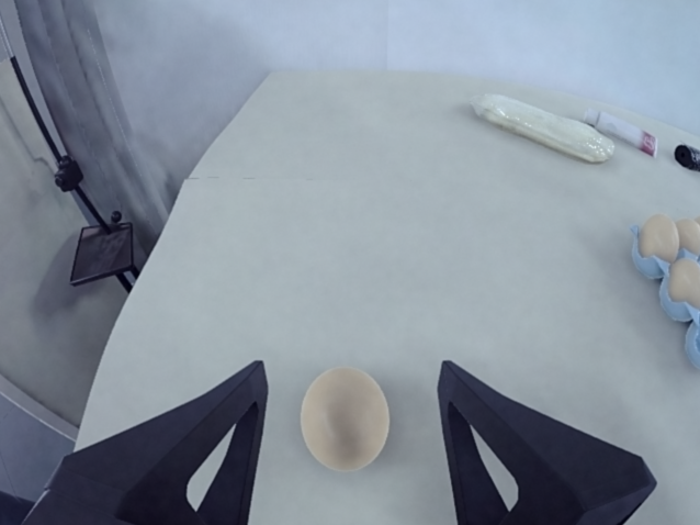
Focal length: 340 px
From this vantage point, how far off is point x=392, y=100?
A: 202.5 cm
B: 423.9 cm
C: 96.7 cm
D: 46.2 cm
Answer:
D
Looking at this photo, is the brown egg at x=343, y=398 or the white container at x=635, y=136 farther from where the picture was taken?
A: the white container
B: the brown egg
Answer:
A
distance from camera to point x=303, y=504?
A: 21.1 cm
B: 13.3 cm
Answer:
B
I need the actual distance from point x=387, y=145 to point x=175, y=271, not the on-screen one.
A: 25.3 cm
B: 11.9 cm
Answer:
A
please estimate depth for point x=414, y=10
A: 49.7 cm
B: 165.1 cm
C: 300.7 cm
D: 90.6 cm
Answer:
A
From the camera, how far is point x=419, y=152?
A: 10.9 cm
B: 19.5 cm
C: 34.9 cm
D: 6.1 cm
Answer:
C
